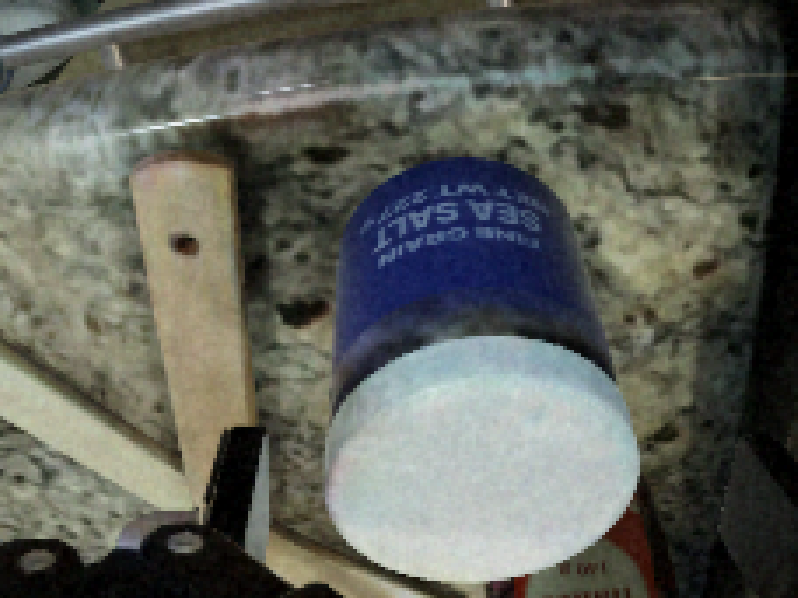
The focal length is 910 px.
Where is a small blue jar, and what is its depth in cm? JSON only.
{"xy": [446, 278], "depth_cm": 18.5}
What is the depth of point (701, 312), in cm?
25.2
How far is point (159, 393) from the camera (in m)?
0.280
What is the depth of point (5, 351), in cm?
26.0
